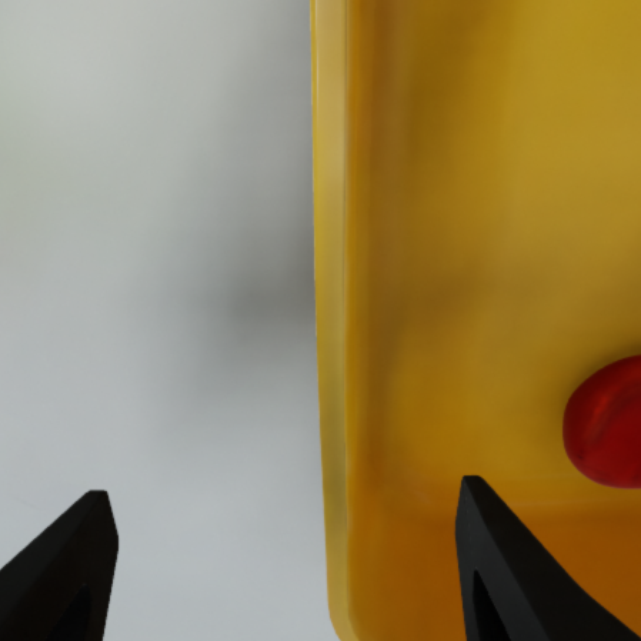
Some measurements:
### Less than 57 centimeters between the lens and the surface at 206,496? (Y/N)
Y

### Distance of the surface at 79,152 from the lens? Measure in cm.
Roughly 16.9 centimeters.

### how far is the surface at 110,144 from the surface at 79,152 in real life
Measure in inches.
Looks like 0.3 inches.

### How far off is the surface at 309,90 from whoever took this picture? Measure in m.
Looks like 0.164 meters.

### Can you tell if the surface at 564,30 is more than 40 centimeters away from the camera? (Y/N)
N

